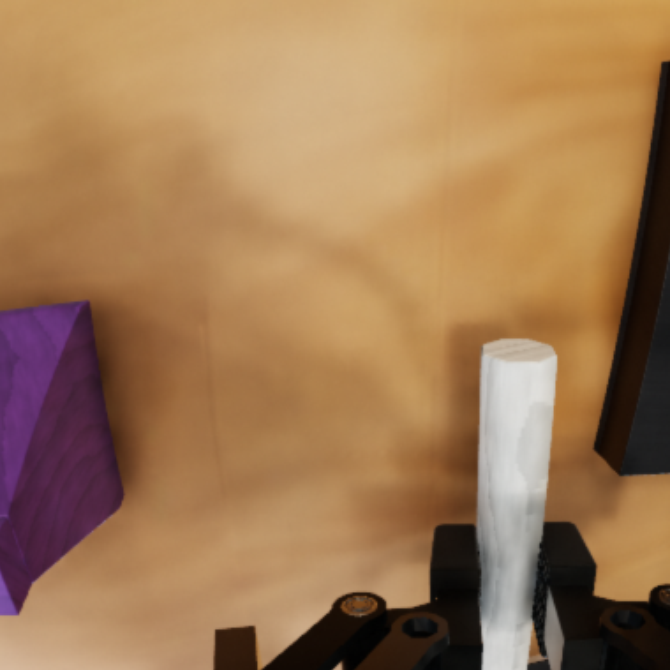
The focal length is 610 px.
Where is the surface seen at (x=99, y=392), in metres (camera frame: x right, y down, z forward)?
(-0.042, 0.009, 0.102)

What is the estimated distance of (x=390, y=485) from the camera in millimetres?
115

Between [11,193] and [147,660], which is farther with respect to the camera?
[147,660]

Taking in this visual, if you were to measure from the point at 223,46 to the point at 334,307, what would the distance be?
48 mm

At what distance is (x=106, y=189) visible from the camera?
0.312ft

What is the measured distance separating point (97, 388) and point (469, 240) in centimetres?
6.9

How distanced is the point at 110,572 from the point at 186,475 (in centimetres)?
3.0

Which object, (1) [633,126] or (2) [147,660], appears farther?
(2) [147,660]

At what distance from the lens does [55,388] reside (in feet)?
0.267

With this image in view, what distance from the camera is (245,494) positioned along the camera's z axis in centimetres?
11.3

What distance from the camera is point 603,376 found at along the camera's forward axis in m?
0.112

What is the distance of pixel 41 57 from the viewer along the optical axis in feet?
0.287

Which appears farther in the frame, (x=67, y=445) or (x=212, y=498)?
(x=212, y=498)

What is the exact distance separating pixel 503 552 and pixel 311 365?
4.6 centimetres

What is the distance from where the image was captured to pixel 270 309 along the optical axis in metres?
0.103

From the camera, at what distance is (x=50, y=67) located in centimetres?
8.8

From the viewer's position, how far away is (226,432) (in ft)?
0.358

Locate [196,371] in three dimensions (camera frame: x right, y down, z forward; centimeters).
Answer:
(-2.4, 0.6, 10.5)

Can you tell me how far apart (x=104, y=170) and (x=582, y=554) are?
10.0 centimetres

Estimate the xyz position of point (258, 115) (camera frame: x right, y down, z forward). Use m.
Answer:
(-0.013, -0.035, 0.094)

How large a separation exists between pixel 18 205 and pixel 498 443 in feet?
0.290
